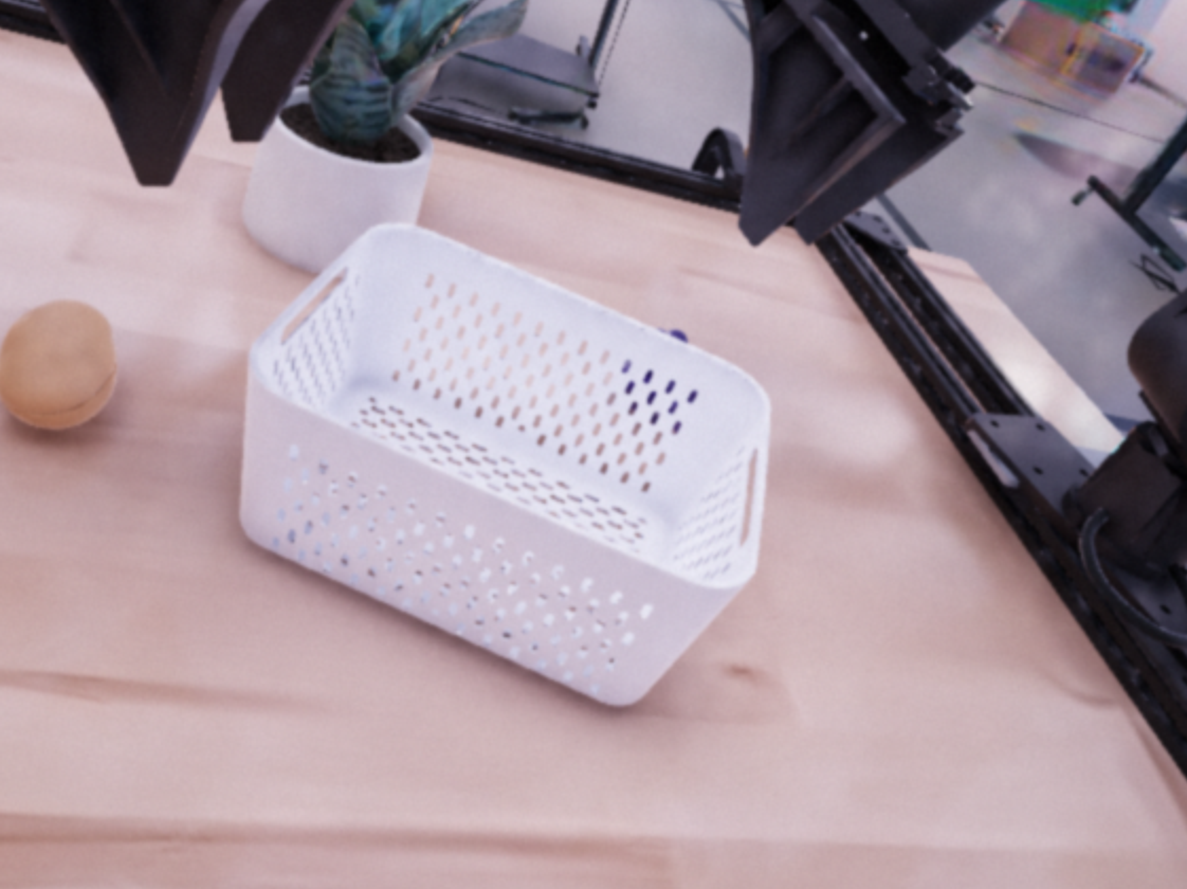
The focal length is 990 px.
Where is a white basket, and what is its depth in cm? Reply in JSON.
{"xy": [293, 392], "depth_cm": 40.4}
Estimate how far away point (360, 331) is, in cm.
46.6
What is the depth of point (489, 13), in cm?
48.2
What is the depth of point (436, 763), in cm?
33.9
